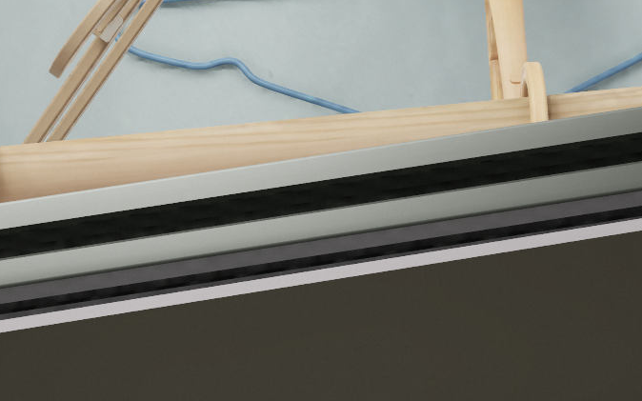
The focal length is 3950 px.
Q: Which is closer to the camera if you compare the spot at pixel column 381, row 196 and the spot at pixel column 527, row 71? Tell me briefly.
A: The spot at pixel column 381, row 196 is closer.
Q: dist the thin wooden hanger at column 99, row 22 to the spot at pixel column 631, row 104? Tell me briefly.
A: approx 1.2 ft
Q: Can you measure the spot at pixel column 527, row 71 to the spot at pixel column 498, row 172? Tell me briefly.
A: approx 1.6 ft
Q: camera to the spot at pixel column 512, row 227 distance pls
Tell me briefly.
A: 4.0 ft, roughly.
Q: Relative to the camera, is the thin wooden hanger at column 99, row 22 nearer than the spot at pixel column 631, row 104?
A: Nope.
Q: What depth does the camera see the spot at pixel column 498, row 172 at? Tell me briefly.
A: Looks like 4.0 ft.
